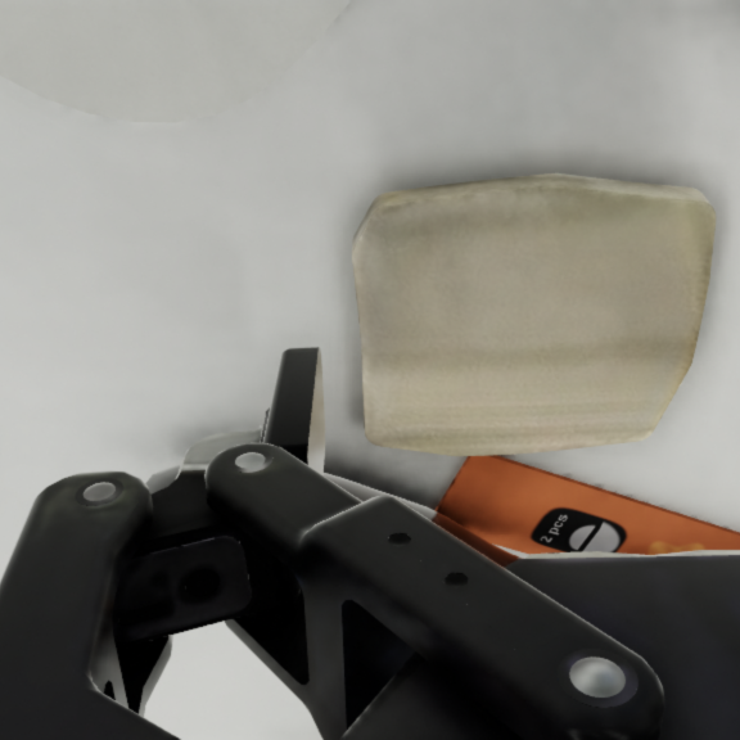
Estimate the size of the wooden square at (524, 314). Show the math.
Actual size ≈ 7.1 cm
Edges: (360, 326), (705, 301)
Size in pixels = √((705 − 360)² + (326 − 301)²) = 346 px
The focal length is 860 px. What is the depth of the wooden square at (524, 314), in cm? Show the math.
Depth = focal length × actual size / size in pixels = 860 × 7.1 / 346 = 17.6 cm
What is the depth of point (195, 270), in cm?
17.3
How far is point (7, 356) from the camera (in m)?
0.181
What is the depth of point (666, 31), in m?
0.151
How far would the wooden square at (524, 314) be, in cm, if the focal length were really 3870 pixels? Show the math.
Depth = focal length × actual size / size in pixels = 3870 × 7.1 / 346 = 79.4 cm
